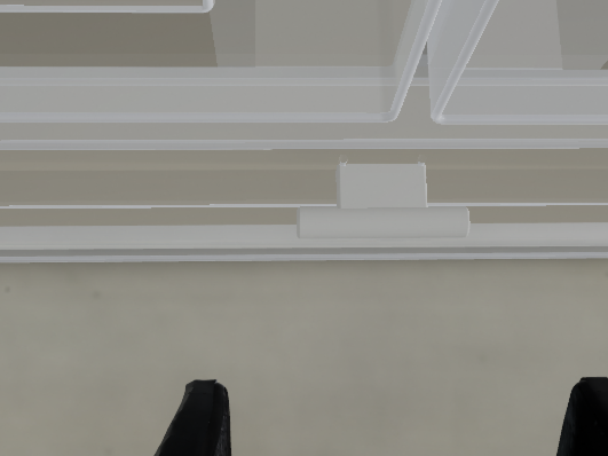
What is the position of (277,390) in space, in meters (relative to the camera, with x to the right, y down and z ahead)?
(-0.008, 0.046, 0.241)

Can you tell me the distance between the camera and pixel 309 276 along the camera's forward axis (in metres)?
0.25

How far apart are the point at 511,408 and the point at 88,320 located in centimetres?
12.4

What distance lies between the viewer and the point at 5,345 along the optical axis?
242mm

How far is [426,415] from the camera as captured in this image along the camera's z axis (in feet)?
0.79

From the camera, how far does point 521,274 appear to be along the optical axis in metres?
0.25

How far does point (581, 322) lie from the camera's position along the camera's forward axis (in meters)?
0.25

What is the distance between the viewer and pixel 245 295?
0.25m

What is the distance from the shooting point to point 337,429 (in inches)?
9.40

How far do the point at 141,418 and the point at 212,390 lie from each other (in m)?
0.12

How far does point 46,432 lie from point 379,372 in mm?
95

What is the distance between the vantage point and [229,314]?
0.808 feet

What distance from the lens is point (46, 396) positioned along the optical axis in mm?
239

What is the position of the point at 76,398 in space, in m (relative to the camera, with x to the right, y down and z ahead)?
(-0.064, 0.048, 0.239)

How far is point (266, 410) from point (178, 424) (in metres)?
0.13

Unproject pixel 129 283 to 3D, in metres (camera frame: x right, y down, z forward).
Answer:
(-0.051, 0.016, 0.248)

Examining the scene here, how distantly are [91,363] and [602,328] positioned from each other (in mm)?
149

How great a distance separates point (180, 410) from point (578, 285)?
0.542 ft
